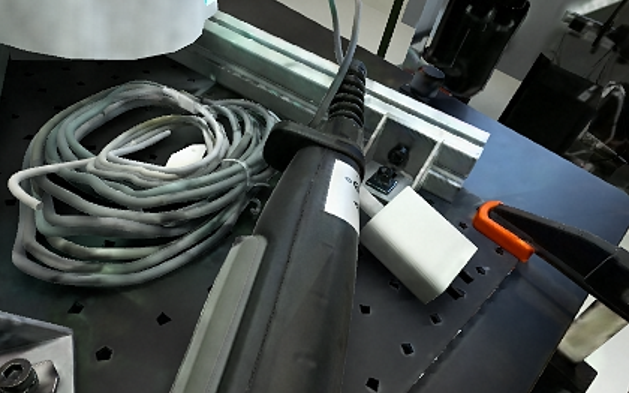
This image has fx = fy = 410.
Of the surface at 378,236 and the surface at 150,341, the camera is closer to the surface at 150,341.
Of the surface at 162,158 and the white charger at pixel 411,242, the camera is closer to the white charger at pixel 411,242.
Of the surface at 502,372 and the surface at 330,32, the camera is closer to the surface at 502,372.
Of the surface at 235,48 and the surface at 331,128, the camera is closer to the surface at 331,128.
